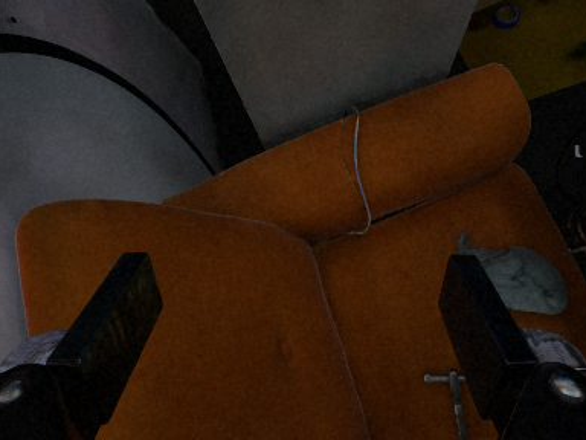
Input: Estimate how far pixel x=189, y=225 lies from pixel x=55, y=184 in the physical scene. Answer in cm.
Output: 21.4 centimetres
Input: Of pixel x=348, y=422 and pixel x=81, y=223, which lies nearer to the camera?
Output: pixel x=81, y=223
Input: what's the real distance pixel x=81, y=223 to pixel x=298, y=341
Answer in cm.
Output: 34.7 centimetres
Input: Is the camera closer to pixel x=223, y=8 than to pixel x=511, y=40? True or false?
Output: true
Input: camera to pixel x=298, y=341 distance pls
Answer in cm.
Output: 58.6 centimetres
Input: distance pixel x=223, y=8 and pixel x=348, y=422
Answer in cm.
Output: 65.1 centimetres
